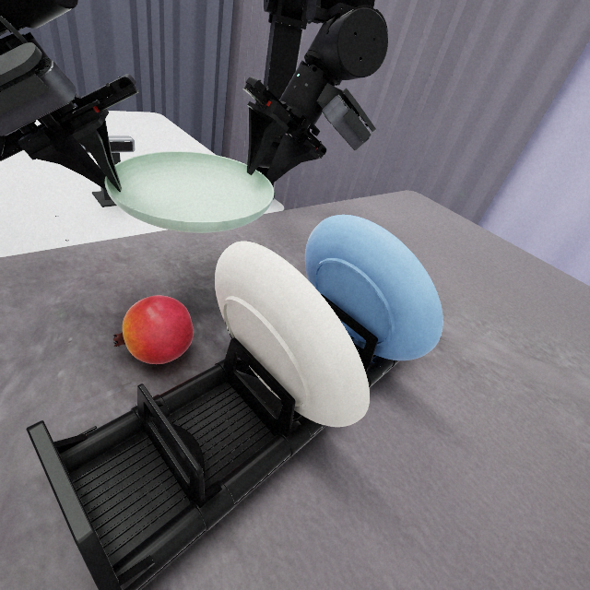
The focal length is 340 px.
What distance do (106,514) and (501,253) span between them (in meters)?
0.946

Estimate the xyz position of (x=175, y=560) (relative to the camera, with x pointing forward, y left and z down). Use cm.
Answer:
(27.4, 9.5, 21.2)

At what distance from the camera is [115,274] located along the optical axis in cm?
51.4

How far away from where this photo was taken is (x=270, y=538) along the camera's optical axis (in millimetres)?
299

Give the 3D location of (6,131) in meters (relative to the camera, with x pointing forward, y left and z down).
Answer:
(0.286, 0.240, -0.136)

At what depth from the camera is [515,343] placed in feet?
1.953

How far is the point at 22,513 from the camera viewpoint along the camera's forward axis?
0.907ft

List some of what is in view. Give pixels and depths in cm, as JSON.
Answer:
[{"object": "white plate", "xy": [282, 337], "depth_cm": 26.4}, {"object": "black plate rack", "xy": [101, 486], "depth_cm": 29.1}, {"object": "red pomegranate", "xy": [171, 330], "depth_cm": 37.0}, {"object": "green plate", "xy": [150, 187], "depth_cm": 45.4}, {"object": "blue plate", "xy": [359, 280], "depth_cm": 37.2}]

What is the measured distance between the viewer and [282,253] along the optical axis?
655mm

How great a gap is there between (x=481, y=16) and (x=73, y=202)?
4.952ft

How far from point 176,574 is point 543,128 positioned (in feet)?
5.262

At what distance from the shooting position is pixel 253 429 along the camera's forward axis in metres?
0.360

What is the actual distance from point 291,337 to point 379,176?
1673mm

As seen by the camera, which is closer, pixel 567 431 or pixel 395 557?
pixel 395 557

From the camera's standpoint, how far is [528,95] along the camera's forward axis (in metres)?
1.222

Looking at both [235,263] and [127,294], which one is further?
[127,294]

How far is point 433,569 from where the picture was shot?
12.13 inches

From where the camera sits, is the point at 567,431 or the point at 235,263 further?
the point at 567,431
